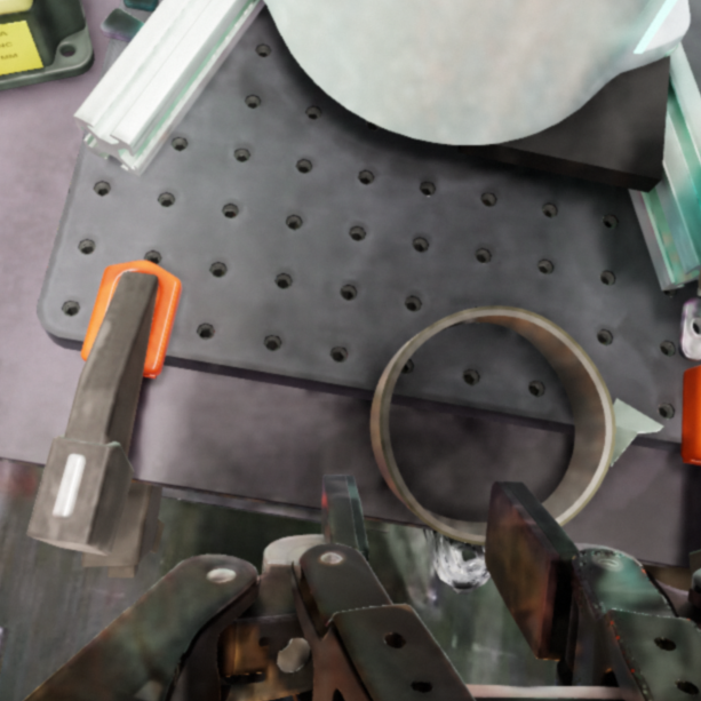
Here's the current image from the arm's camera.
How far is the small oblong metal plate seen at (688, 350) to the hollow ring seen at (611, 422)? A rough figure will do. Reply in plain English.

The real-world distance between the small oblong metal plate seen at (688, 350) and the hollow ring seen at (611, 422) is approximately 6 centimetres.

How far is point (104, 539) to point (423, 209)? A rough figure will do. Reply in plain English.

The real-world distance between point (104, 539) and point (423, 209) is approximately 17 centimetres.

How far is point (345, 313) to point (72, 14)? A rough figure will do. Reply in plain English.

The real-world distance between point (345, 313) and point (72, 14) is approximately 17 centimetres.

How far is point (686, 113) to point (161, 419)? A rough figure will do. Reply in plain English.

The real-world distance between point (686, 113) and point (161, 419) is approximately 24 centimetres.

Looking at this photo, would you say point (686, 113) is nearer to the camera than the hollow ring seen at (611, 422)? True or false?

False.

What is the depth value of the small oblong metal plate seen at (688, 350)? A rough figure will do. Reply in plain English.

In this image, the depth of the small oblong metal plate seen at (688, 350) is roughly 29 centimetres.

